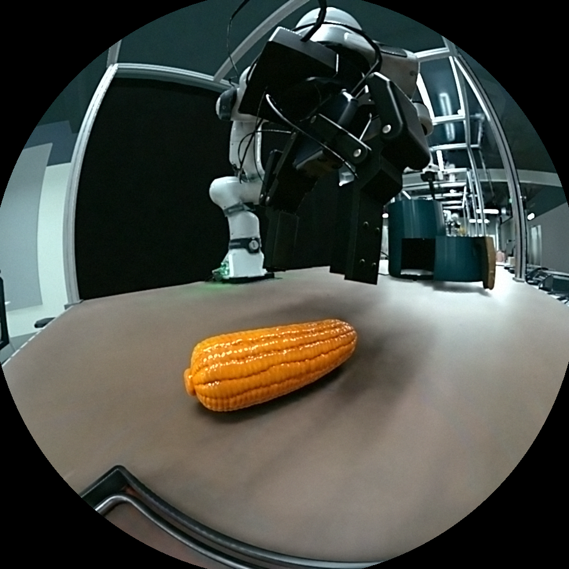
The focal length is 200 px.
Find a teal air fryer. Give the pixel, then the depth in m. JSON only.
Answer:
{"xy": [419, 256], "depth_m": 0.672}

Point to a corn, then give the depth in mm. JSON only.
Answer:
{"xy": [292, 357], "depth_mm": 113}

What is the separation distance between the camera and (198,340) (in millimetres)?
222

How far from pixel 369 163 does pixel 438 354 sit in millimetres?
175

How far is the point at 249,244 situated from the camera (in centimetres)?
69.4

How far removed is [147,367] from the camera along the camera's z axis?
0.152 meters

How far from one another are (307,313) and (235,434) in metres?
0.238

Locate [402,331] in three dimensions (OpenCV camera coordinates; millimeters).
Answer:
(141, 56, 210)

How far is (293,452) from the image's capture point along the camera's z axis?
7.7 centimetres

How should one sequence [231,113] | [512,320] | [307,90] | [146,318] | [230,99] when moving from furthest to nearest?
[231,113], [230,99], [146,318], [512,320], [307,90]

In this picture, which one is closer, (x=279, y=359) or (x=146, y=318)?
(x=279, y=359)

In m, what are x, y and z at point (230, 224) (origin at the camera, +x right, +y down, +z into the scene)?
(-0.194, -0.219, 0.697)

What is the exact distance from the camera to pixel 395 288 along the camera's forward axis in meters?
0.465

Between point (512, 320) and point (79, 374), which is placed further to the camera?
point (512, 320)

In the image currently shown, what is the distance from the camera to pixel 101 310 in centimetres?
35.5

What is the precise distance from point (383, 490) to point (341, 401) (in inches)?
2.69

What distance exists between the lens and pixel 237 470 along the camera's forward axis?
0.064 metres

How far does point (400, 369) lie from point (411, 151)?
0.498ft

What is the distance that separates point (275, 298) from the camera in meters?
0.442
